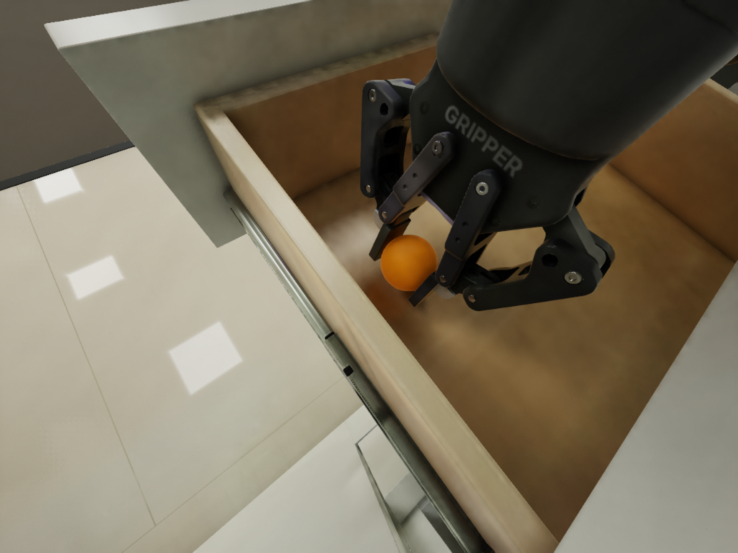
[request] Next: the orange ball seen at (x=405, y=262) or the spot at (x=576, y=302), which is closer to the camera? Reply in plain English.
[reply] The orange ball seen at (x=405, y=262), I think.
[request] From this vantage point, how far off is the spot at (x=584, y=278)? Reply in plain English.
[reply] About 95 millimetres.
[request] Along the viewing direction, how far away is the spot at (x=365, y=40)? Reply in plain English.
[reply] 176 millimetres from the camera.
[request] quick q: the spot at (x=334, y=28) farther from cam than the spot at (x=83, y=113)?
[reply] no
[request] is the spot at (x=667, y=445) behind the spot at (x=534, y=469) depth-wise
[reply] no
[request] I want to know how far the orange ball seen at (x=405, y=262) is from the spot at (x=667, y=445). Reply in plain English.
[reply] The distance is about 126 millimetres.
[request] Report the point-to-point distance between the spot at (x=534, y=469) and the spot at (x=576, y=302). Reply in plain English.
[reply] roughly 141 millimetres
